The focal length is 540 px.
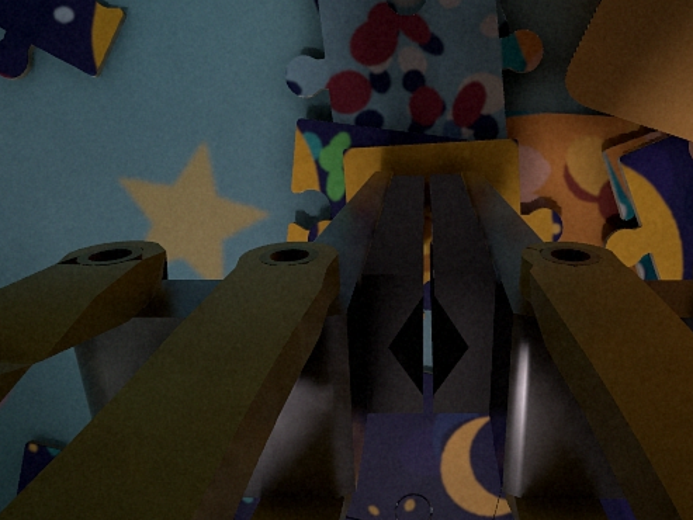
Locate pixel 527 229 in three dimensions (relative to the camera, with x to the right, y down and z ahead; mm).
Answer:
(27, -5, 78)

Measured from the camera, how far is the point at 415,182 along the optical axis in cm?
12.0

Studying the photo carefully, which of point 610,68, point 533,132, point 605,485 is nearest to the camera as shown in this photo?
point 605,485

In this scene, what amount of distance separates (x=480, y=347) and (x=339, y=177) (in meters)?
0.082

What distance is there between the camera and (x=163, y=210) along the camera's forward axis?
15.5 centimetres

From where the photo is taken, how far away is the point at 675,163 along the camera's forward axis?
4.90 inches

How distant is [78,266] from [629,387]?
5.1cm

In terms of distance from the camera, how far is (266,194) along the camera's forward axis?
151 mm

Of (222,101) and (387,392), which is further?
(222,101)

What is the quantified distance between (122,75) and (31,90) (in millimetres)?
25

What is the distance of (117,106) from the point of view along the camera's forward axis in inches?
6.10

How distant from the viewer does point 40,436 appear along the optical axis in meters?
0.167

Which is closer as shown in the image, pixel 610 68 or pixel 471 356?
pixel 471 356

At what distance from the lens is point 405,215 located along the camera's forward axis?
92mm

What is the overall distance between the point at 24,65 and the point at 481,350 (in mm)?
148

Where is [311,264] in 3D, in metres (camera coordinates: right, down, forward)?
(-0.003, 0.000, 0.053)

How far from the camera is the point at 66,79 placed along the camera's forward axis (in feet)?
0.513

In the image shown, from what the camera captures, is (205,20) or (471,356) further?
(205,20)

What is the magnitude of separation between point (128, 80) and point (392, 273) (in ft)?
0.391

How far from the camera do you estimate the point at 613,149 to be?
0.128 meters

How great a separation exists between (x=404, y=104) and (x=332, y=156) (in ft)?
0.075

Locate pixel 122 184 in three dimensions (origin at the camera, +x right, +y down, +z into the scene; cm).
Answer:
(-6.0, -2.0, 15.7)

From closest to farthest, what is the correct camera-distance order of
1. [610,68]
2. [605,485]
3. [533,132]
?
1. [605,485]
2. [610,68]
3. [533,132]
